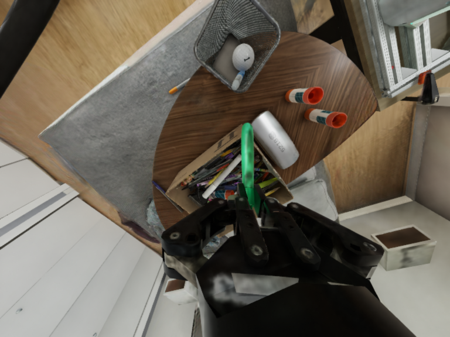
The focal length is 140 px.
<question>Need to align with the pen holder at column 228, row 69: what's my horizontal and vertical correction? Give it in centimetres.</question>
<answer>left: 1.8 and up: 19.2</answer>
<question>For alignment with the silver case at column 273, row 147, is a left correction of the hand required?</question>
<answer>No.</answer>
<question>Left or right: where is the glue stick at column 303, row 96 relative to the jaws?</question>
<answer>right</answer>
